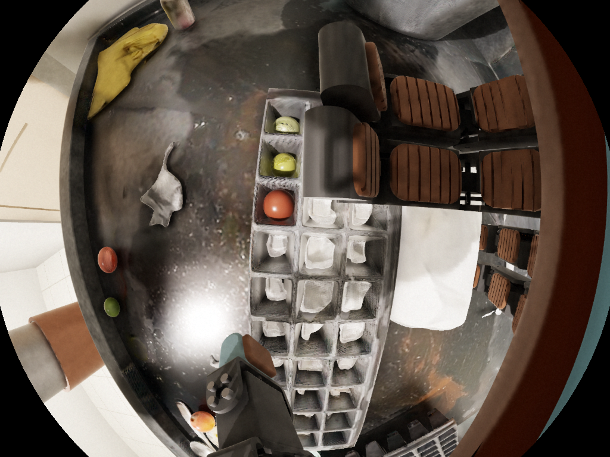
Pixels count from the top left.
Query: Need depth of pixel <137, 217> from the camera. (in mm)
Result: Somewhere near 152 mm.
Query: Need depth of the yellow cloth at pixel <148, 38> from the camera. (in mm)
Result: Somewhere near 135 mm.
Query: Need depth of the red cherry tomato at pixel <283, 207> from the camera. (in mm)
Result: Somewhere near 123 mm.
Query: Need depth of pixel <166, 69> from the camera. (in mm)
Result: Somewhere near 152 mm.
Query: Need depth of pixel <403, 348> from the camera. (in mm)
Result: Somewhere near 163 mm.
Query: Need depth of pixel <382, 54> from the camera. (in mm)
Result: Somewhere near 163 mm.
